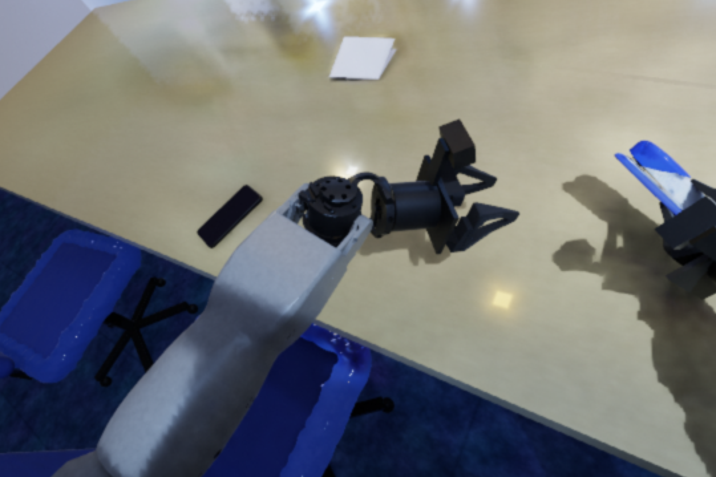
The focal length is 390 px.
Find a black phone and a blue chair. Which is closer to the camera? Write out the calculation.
Black phone: pixel (215, 230), depth ≈ 83.6 cm
Blue chair: pixel (51, 307), depth ≈ 144.9 cm
Compare the depths: 83.6 < 144.9
Closer: black phone
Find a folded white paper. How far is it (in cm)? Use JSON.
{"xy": [361, 64], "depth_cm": 94.4}
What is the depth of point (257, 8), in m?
1.39
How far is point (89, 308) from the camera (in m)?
1.34
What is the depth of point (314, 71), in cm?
103.2
